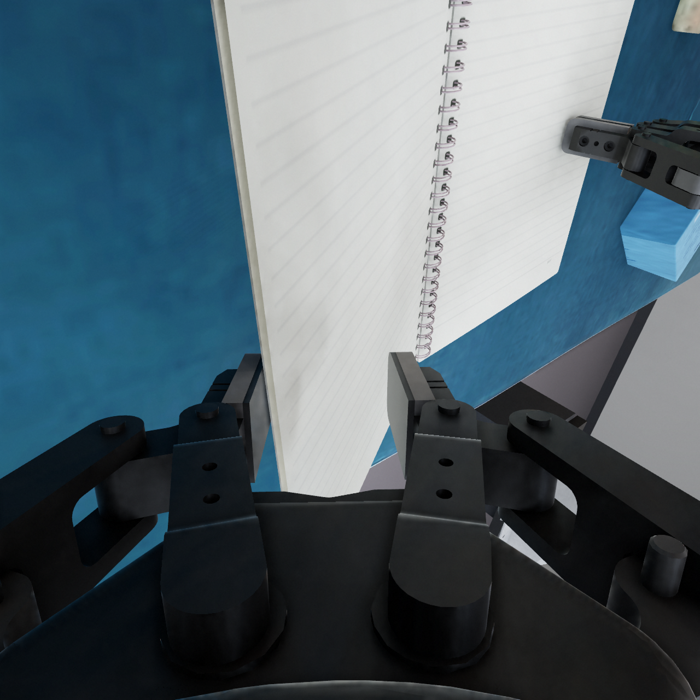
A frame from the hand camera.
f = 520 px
Prompt: Out of the surface at (x=321, y=265) and the surface at (x=521, y=687), which one is the farther away?
A: the surface at (x=321, y=265)
B: the surface at (x=521, y=687)
Response: A

Prompt: Could you work out the distance between the surface at (x=9, y=560) and the surface at (x=396, y=401)?
A: 0.064 metres
B: 0.093 metres
Response: B

Prompt: Could you work out the distance between the surface at (x=521, y=687) and the surface at (x=321, y=265)?
A: 0.122 metres
B: 0.253 metres
Response: A

Prompt: distance camera the surface at (x=675, y=515)
A: 0.082 metres
B: 0.043 metres
C: 0.023 metres
D: 0.012 metres
Response: A

